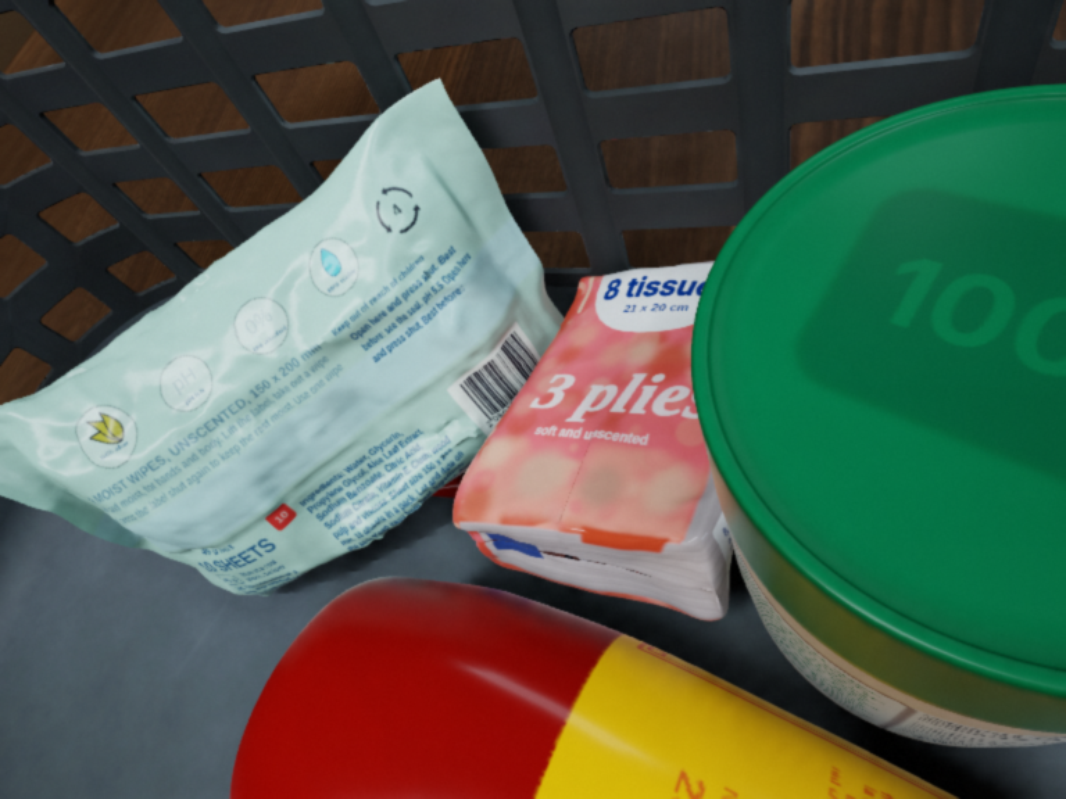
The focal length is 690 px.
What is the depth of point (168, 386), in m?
0.139
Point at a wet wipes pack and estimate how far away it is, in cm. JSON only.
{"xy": [243, 364], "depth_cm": 13.9}
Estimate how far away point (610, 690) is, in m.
0.101
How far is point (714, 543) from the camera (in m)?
0.110
